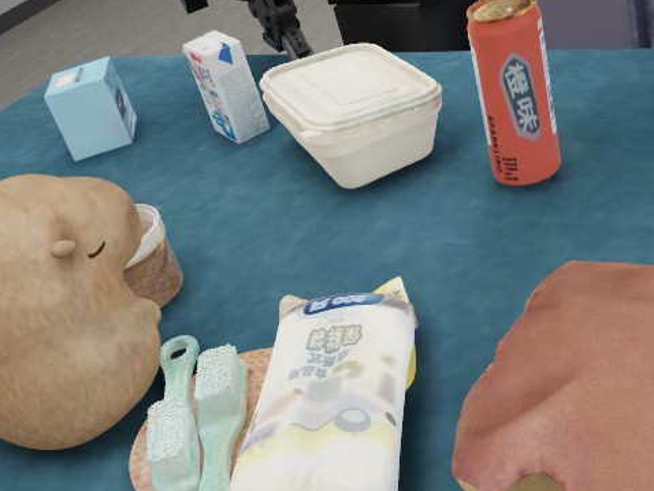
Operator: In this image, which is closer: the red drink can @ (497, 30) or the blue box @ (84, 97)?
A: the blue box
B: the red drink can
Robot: B
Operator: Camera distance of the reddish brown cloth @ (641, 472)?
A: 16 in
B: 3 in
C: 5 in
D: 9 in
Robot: A
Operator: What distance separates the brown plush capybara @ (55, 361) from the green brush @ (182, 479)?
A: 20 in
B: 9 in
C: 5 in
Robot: C
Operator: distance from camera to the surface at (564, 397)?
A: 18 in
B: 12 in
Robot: A
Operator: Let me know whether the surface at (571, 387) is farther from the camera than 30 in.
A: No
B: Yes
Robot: A
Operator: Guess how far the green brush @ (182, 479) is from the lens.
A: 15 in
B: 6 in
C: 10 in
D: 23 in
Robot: D
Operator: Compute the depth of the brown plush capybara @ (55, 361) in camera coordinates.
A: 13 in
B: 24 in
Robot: B
